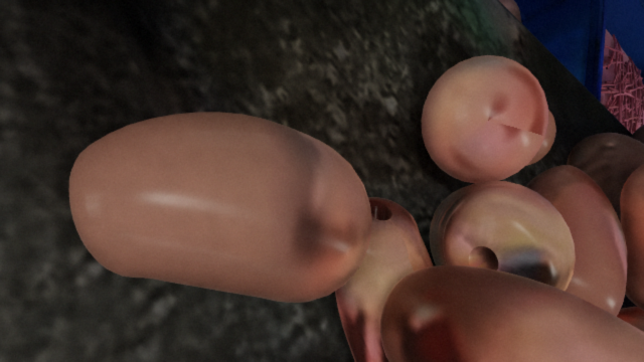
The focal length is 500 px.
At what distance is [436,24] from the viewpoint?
346 millimetres

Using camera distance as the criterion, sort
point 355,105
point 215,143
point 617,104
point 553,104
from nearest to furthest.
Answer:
point 215,143, point 355,105, point 553,104, point 617,104

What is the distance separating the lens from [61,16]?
0.20 m

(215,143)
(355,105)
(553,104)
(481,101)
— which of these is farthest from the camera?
(553,104)

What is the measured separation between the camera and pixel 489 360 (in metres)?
0.17

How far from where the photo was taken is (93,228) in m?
0.15

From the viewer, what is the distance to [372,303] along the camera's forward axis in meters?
0.23

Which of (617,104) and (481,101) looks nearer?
(481,101)

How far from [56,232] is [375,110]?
0.595 ft

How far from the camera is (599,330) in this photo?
165mm

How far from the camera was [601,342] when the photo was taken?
161mm

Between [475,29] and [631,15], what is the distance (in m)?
1.09

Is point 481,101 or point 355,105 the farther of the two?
point 355,105

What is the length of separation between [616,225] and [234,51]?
0.25 meters

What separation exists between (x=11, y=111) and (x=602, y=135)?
1.308 ft

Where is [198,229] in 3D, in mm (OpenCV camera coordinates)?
(-39, 15, 157)

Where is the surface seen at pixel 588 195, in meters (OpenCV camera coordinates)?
(0.170, 0.009, 0.321)

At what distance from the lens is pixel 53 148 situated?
19.0cm

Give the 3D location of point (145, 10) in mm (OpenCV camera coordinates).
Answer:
(-78, -75, 221)

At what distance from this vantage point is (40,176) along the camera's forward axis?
0.19 meters

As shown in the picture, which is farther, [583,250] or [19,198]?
[583,250]

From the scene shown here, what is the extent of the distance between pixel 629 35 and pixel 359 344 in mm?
1360

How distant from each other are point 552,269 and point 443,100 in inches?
3.97
